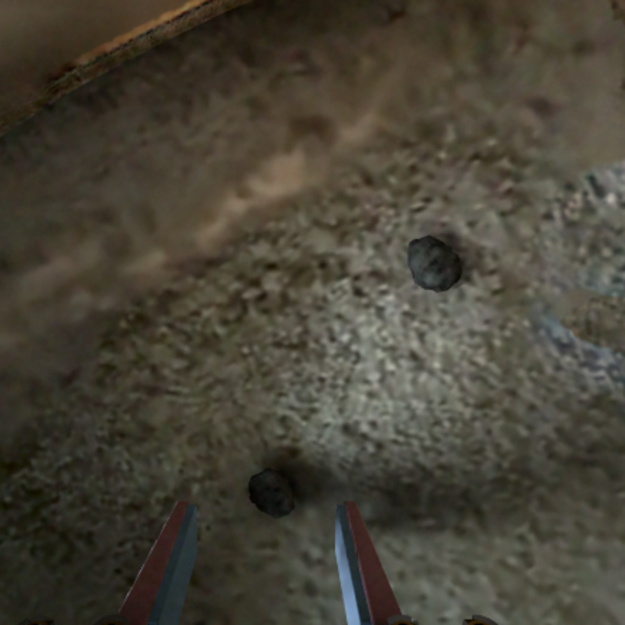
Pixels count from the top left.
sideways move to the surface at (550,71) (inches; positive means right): +4.2
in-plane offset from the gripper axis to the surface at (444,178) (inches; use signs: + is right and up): +2.8, +5.1
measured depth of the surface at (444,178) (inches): 7.8
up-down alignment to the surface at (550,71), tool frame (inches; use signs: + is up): +6.6
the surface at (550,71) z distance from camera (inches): 7.4
